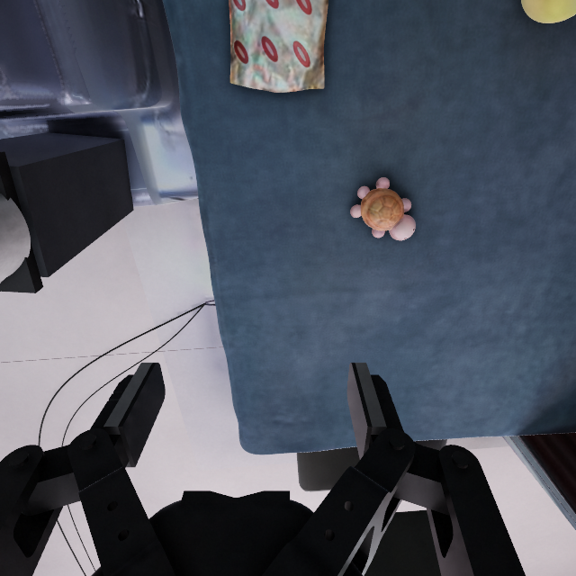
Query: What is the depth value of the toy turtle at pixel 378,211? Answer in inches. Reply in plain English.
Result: It's roughly 15.6in from the lens.
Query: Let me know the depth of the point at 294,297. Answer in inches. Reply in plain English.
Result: It's roughly 18.8in from the lens.
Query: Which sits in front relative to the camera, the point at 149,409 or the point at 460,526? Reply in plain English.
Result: Should be the point at 460,526.
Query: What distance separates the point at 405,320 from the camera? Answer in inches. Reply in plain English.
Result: 19.9in.
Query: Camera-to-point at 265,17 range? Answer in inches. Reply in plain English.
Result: Looks like 12.1in.
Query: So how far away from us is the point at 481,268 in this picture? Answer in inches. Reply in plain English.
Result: 18.5in.
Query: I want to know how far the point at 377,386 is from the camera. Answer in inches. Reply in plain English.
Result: 5.6in, roughly.
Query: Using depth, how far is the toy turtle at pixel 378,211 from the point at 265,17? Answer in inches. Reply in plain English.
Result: Just about 8.6in.
